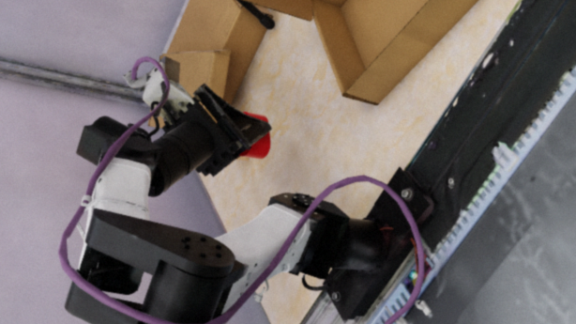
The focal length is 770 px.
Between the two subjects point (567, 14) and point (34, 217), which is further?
point (34, 217)

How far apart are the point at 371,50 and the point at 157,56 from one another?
2.231 ft

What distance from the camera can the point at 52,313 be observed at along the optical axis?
1.049 m

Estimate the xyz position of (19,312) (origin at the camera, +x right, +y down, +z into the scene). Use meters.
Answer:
(-0.359, 0.200, 1.023)

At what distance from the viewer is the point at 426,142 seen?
3.082 ft

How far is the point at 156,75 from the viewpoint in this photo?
980 mm

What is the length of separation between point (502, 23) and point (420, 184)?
0.211 m

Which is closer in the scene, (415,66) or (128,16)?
(415,66)

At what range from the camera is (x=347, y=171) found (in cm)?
104.7

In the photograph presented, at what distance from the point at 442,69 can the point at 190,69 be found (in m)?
0.489

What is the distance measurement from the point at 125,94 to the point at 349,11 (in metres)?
0.660

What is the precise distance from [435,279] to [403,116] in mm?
213

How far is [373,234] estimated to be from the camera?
91.2cm

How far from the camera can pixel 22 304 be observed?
103.7cm

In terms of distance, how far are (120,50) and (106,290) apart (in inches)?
37.52

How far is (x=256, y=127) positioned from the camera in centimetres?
104.1

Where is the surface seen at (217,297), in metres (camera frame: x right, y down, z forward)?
(-0.059, 0.113, 0.643)

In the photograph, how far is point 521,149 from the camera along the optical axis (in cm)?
81.1

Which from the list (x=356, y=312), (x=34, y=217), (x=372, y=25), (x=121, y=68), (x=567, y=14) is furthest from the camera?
(x=121, y=68)

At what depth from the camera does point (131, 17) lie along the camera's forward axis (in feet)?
4.973

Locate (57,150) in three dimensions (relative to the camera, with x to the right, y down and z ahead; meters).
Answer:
(-0.409, -0.020, 1.360)

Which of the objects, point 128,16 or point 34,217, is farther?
point 128,16

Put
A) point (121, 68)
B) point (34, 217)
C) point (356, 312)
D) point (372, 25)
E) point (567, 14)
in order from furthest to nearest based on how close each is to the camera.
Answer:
point (121, 68) > point (34, 217) > point (372, 25) > point (356, 312) > point (567, 14)
